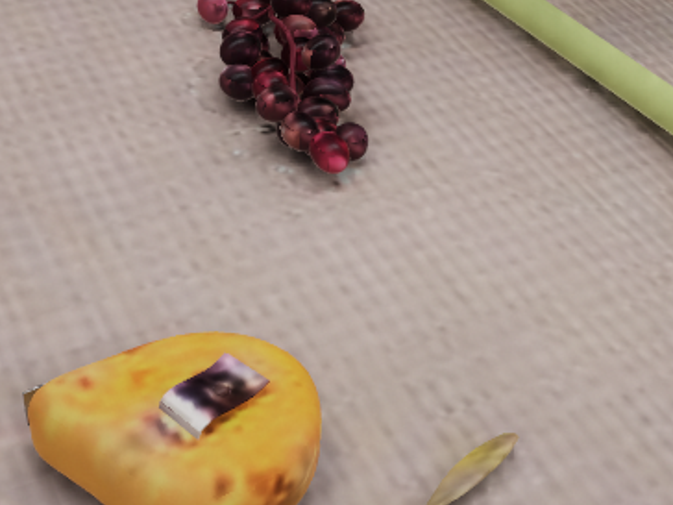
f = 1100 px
farther one between the yellow tape measure @ (250, 422) and pixel (213, 252) = pixel (213, 252)
dist the yellow tape measure @ (250, 422) to pixel (213, 252) (cm) = 12
estimated depth of pixel (311, 356) (cm) = 41
measured depth of pixel (41, 197) (cm) = 47
pixel (41, 197) to pixel (511, 394) dist (cm) = 21
pixel (546, 67) depth estimate (cm) = 58
camera-to-pixel (511, 394) distance (cm) = 40
